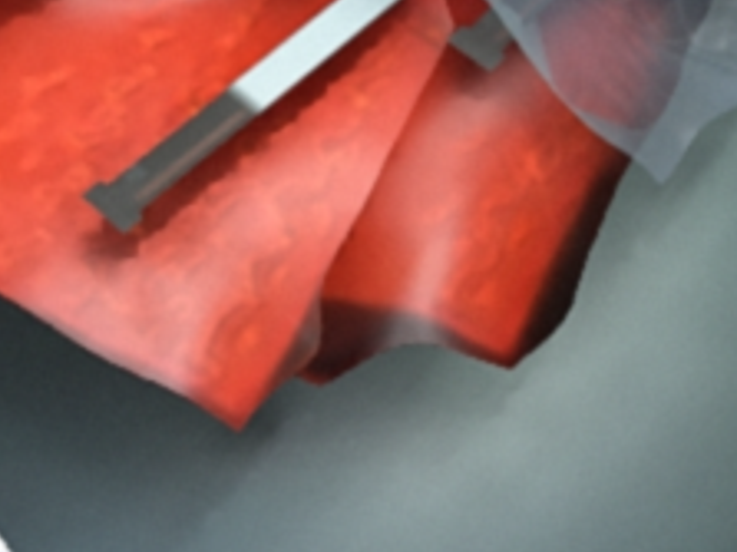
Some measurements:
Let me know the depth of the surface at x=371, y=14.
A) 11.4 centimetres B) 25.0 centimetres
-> B
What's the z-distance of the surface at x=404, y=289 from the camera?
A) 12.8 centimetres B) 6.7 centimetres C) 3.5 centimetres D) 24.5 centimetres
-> D
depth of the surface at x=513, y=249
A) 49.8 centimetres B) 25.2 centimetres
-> B
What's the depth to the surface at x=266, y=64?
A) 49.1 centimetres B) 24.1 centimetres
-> B
